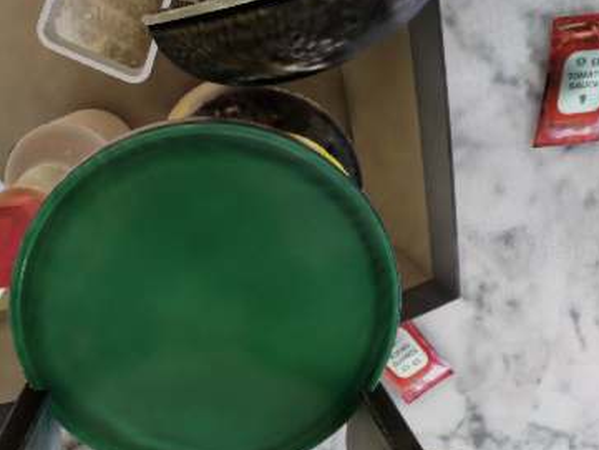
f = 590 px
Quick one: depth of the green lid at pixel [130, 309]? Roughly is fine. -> 0.13 meters
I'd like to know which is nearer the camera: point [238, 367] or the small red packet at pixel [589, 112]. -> point [238, 367]
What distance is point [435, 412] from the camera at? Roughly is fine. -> 0.41 meters
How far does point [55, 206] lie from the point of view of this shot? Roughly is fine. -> 0.12 meters
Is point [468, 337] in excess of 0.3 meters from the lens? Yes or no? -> yes
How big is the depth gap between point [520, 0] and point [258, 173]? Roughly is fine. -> 0.22 meters
